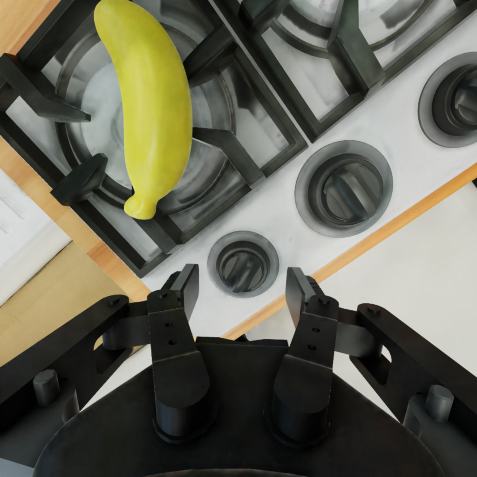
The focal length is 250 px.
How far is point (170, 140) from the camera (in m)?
0.11
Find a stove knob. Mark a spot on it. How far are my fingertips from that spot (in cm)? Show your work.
Where the fingertips would meet: pixel (242, 282), depth ≈ 15.2 cm
Stove knob: pixel (239, 266), depth ≈ 16.0 cm
Forward = object depth - fingertip depth = 16.0 - 15.2 = 0.8 cm
Right of the fingertips ≈ -0.2 cm
Down from the fingertips ≈ -0.9 cm
Distance = √(forward² + right² + down²) = √(0.8² + (-0.2)² + (-0.9)²) = 1.2 cm
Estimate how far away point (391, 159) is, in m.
0.15
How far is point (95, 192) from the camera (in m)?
0.16
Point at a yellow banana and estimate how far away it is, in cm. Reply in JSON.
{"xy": [138, 59], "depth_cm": 9.9}
